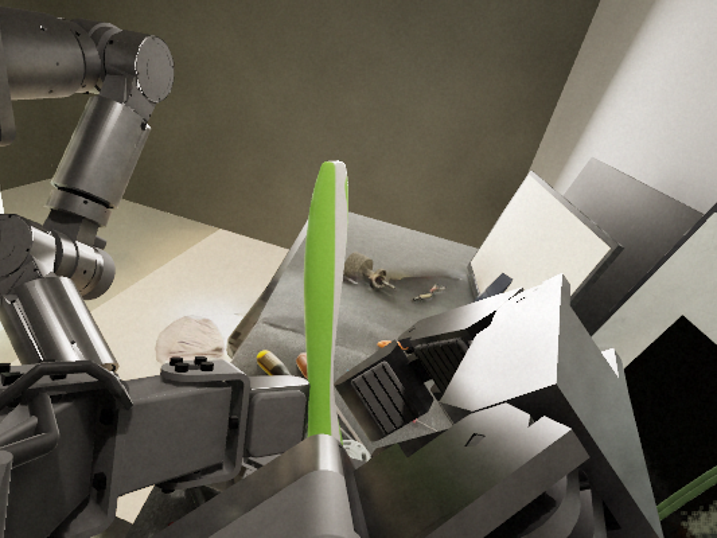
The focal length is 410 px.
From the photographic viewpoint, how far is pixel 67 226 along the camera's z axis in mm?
489

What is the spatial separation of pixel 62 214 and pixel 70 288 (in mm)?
131

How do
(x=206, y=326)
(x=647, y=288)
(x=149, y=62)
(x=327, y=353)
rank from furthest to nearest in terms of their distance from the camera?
(x=206, y=326)
(x=647, y=288)
(x=149, y=62)
(x=327, y=353)

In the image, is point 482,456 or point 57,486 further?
point 57,486

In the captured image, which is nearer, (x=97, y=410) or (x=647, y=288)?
(x=97, y=410)

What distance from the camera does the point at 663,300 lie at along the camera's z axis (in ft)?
2.13

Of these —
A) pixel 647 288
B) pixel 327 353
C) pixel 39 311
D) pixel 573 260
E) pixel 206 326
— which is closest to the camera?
pixel 327 353

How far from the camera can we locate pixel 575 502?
0.160ft

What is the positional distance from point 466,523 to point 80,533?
0.316ft

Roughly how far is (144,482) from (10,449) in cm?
4.5

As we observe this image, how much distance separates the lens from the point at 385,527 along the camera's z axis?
4.6 cm

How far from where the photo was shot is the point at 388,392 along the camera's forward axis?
0.14 m

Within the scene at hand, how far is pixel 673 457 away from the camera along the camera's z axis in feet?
1.73

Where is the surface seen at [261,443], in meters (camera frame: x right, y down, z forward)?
(-0.030, 0.053, 0.124)

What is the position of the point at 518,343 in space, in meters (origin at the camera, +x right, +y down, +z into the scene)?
(0.028, 0.013, 0.075)

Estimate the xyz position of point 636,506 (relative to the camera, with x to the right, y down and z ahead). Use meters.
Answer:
(0.035, 0.030, 0.054)

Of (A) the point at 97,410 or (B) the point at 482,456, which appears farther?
(A) the point at 97,410

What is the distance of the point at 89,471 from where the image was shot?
0.10 m

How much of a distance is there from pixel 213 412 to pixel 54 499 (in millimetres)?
40

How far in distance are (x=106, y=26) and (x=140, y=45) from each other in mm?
79

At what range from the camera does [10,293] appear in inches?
15.91

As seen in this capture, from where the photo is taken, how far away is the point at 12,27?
410 mm

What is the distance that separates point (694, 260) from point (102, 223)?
82.5 centimetres
